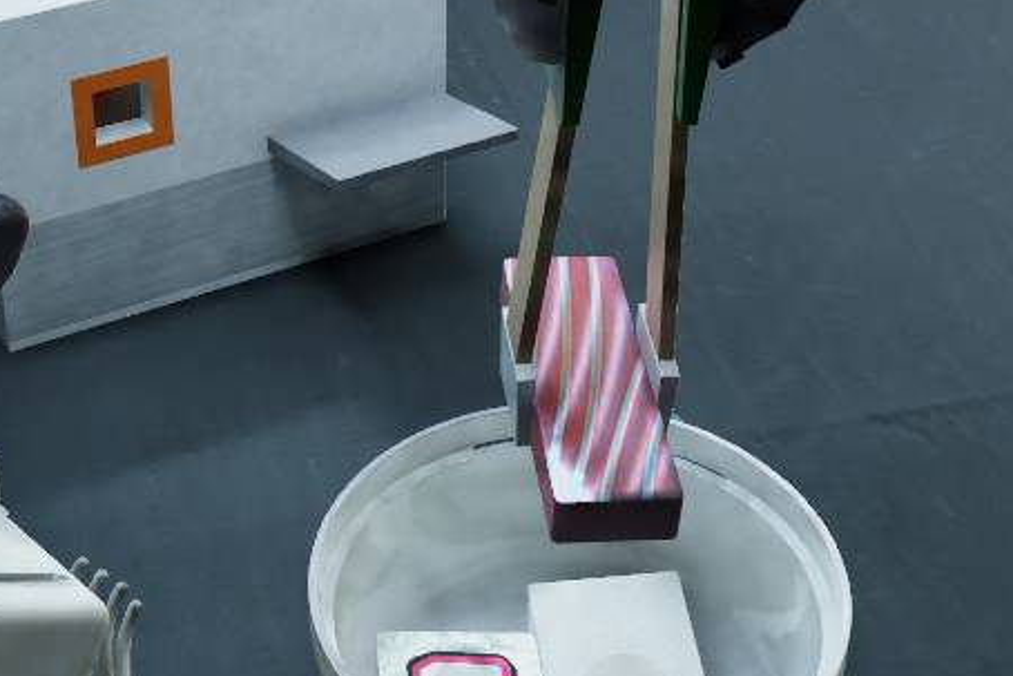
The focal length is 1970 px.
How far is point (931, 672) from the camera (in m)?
0.482
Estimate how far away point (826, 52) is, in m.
0.758
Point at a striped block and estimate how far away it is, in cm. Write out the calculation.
Position in the image: (619, 445)
Edges: (533, 414), (653, 389)
Apparent size = √((653 − 533)² + (414 − 389)²) = 123 px
Actual size ≈ 2.7 cm
Depth = focal length × actual size / apparent size = 1970 × 2.7 / 123 = 43.2 cm
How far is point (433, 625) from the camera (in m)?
0.489
